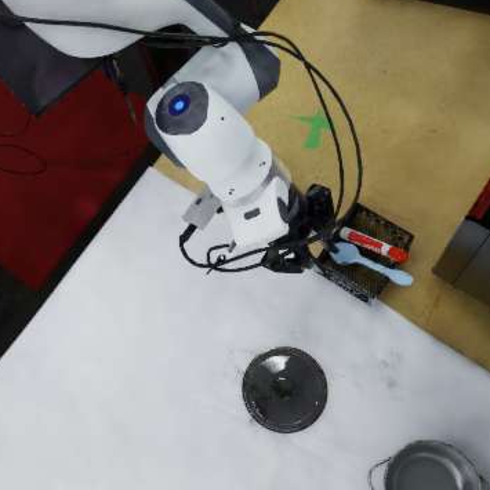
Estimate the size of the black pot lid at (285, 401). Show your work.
Actual span ≈ 12.3 cm
Edge pixels: (285, 346), (285, 433)
Apparent span = 433 − 346 = 87 px
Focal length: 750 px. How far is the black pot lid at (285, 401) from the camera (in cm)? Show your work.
Distance from the camera = focal length × actual span / apparent span = 750 × 12.3 / 87 = 106.0 cm
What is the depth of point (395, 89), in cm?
121.4
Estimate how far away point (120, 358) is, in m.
1.159
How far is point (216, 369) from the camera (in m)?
1.128
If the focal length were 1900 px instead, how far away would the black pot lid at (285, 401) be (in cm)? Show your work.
Distance from the camera = focal length × actual span / apparent span = 1900 × 12.3 / 87 = 268.6 cm
